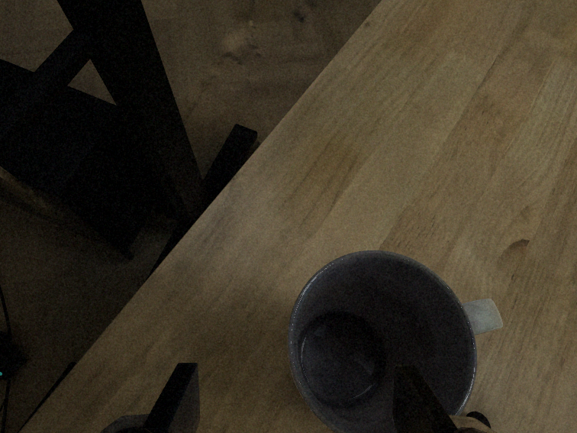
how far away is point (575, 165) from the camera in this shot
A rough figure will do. about 15 inches
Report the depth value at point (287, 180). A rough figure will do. about 14 inches
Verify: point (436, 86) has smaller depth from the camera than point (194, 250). no
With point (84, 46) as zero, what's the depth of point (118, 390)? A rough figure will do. about -5 inches
